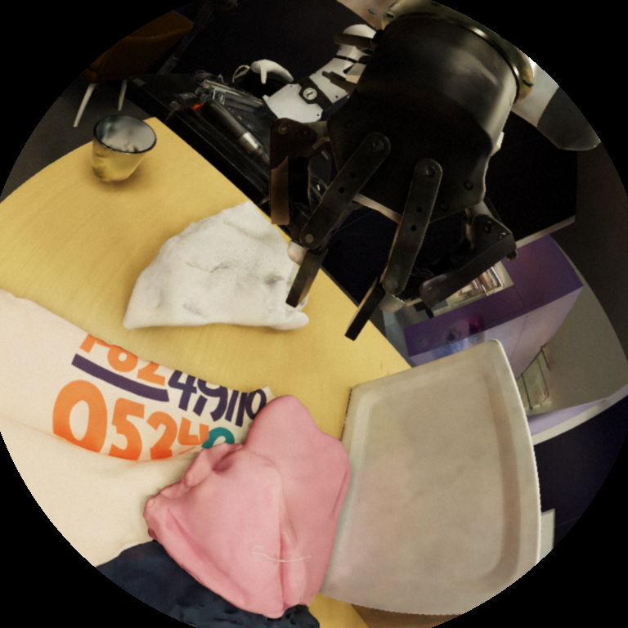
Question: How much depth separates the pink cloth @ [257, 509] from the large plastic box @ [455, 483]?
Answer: About 2.1 inches

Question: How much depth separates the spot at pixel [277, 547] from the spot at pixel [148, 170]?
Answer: About 3.4 inches

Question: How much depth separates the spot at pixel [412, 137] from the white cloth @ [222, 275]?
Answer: About 5.8 inches

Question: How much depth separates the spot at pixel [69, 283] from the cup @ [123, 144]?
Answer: About 1.7 inches

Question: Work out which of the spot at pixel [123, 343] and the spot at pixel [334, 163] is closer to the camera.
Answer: The spot at pixel [123, 343]

